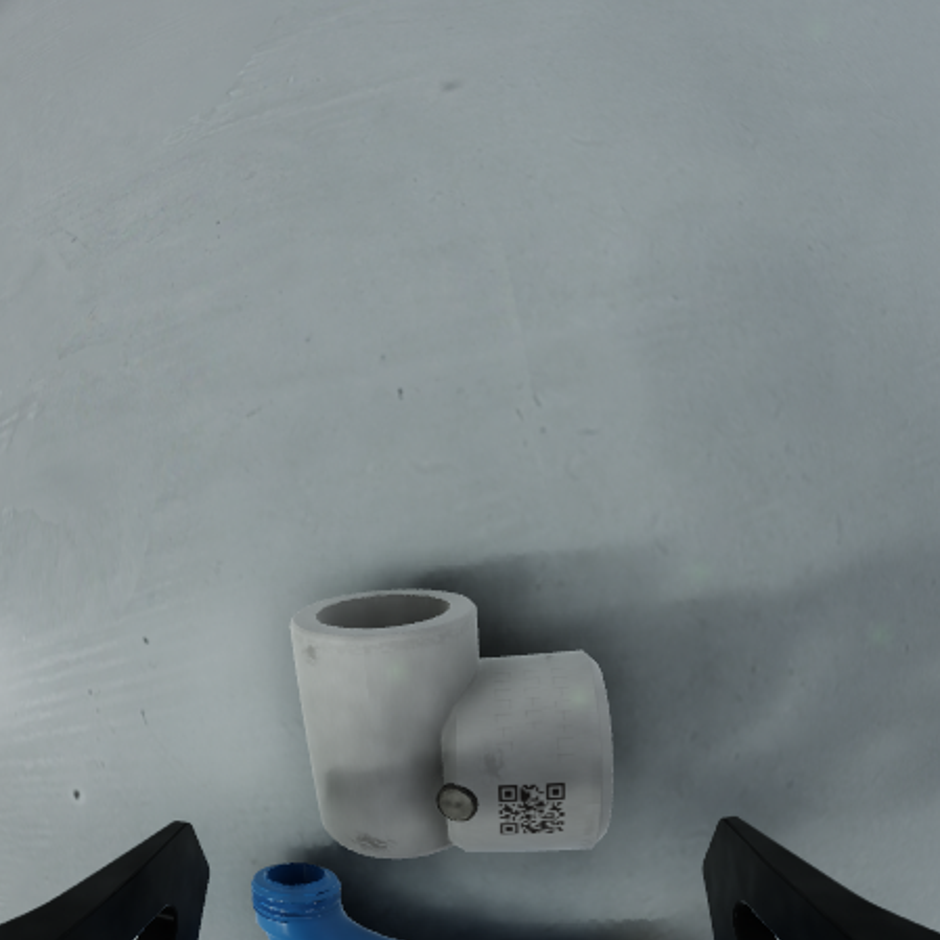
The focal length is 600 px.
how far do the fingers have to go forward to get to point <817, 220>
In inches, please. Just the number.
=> 4
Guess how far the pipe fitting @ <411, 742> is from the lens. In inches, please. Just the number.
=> 4
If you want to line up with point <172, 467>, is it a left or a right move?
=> left
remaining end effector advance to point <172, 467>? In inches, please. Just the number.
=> 3
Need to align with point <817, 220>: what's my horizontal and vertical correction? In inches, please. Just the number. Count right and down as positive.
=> [+4, -5]
